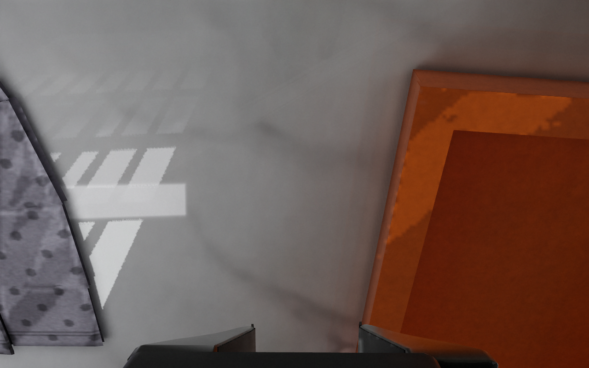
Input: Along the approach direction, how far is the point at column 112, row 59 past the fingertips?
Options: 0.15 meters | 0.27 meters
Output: 0.15 meters
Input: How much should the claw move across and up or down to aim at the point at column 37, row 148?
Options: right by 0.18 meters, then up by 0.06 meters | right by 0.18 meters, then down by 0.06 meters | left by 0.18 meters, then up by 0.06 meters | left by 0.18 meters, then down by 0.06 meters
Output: left by 0.18 meters, then up by 0.06 meters
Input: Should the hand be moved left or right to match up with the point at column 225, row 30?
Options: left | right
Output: left
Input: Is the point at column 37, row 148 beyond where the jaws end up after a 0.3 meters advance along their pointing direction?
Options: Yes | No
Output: No
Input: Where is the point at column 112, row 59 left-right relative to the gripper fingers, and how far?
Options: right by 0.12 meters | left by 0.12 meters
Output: left by 0.12 meters
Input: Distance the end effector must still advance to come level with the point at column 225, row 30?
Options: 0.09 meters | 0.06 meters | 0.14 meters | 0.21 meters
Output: 0.14 meters
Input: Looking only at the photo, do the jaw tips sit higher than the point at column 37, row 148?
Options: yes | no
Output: no
